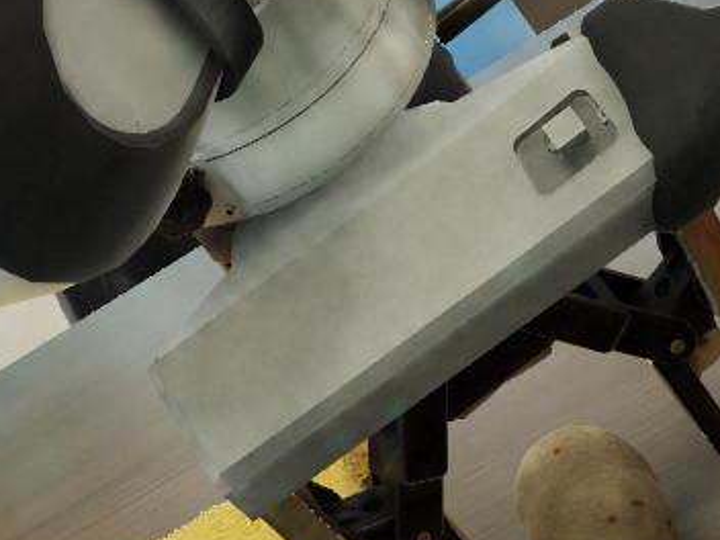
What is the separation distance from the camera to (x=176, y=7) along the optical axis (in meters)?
0.509

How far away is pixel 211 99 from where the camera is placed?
516 mm

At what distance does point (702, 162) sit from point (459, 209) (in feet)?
0.171

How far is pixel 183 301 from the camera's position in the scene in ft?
3.454

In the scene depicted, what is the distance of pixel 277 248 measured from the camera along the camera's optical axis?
1.933ft

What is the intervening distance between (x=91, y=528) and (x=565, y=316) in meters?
0.319

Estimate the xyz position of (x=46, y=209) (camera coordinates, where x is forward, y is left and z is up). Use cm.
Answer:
(48.5, 5.6, 1.1)

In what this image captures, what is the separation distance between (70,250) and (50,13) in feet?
0.146

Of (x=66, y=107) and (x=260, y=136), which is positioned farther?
(x=260, y=136)

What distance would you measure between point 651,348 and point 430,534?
0.247 feet

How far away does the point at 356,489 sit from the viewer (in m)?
0.814

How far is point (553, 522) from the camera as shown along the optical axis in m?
0.711

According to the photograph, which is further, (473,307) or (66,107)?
(473,307)

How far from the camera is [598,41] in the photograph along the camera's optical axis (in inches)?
22.54

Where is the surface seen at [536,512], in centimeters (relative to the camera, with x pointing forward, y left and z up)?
(71.8, -4.7, -6.5)

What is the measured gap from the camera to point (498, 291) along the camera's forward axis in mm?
560

